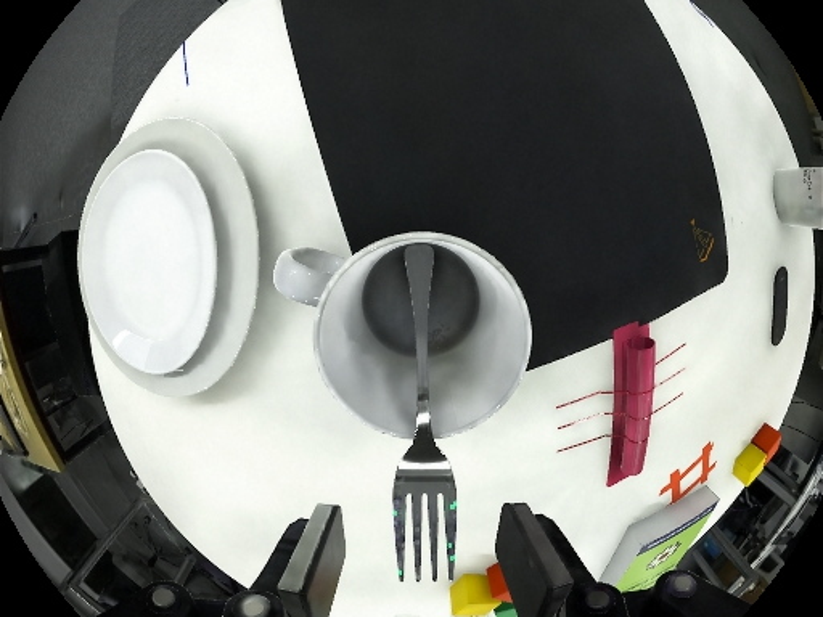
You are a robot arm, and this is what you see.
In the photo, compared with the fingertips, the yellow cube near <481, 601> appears lower.
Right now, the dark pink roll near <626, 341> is 0.238 m from the gripper tips.
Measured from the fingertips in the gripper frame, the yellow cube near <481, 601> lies 0.083 m right, 0.296 m down and 0.181 m forward.
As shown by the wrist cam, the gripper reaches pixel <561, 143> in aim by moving up.
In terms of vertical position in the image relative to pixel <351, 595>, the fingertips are further up.
